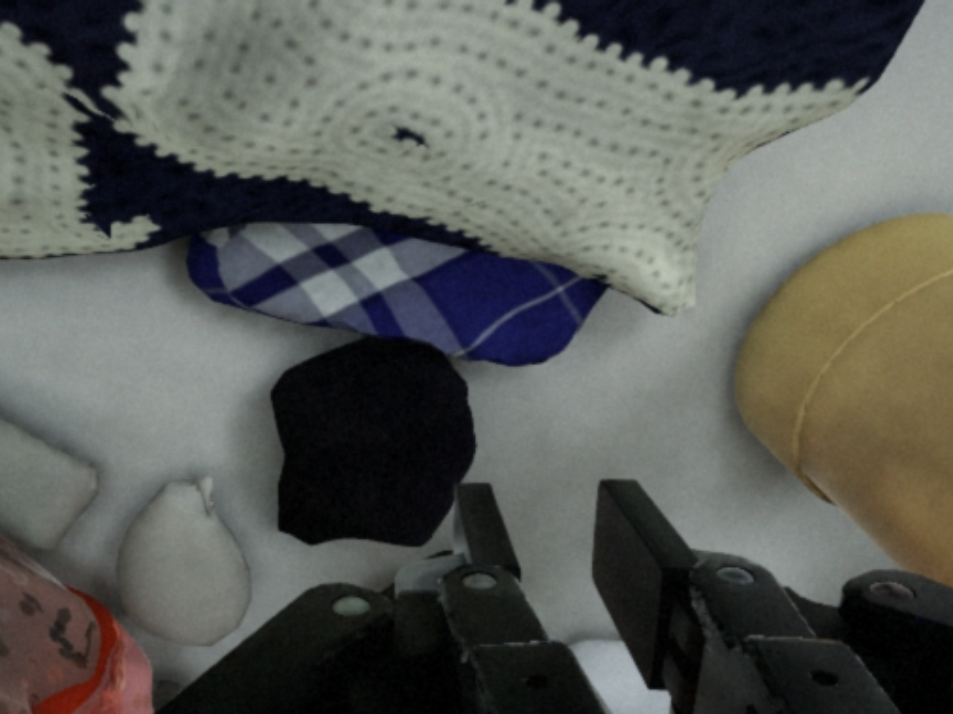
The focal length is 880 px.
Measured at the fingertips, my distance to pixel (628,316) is 15.2 cm.
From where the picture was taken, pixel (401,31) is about 16.9 cm away.
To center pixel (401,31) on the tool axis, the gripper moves 2.8 cm left and 9.0 cm up.
